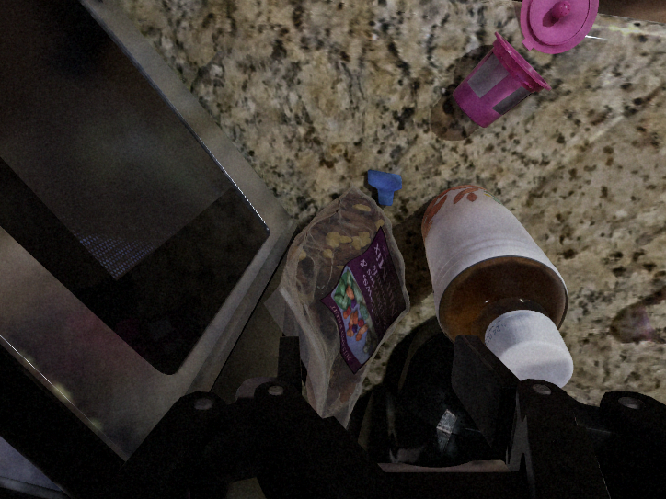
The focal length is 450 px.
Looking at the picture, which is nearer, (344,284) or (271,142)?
(344,284)

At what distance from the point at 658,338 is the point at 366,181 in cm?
28.1

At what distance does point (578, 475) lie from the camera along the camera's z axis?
0.084 m

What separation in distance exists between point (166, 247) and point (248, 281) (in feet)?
0.187

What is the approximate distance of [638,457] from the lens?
0.113 metres

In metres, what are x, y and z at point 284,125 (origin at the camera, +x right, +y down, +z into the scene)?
(-0.041, -0.101, 0.372)

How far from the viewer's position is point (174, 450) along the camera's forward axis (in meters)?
0.089

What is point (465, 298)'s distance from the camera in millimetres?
233

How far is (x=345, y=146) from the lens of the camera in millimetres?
374

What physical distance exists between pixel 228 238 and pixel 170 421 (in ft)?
0.560

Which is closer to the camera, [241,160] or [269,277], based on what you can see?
[269,277]

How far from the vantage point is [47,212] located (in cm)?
15.5

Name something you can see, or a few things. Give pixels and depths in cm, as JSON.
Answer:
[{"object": "blue clip", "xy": [386, 184], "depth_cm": 37.3}, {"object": "snack packet", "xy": [347, 320], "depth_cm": 29.7}]

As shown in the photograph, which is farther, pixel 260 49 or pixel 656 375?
pixel 656 375

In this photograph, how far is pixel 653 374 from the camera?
0.421m

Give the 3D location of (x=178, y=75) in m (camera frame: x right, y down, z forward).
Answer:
(-0.128, -0.142, 0.365)

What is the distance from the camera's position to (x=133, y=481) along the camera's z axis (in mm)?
80

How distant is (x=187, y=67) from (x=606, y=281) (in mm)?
385
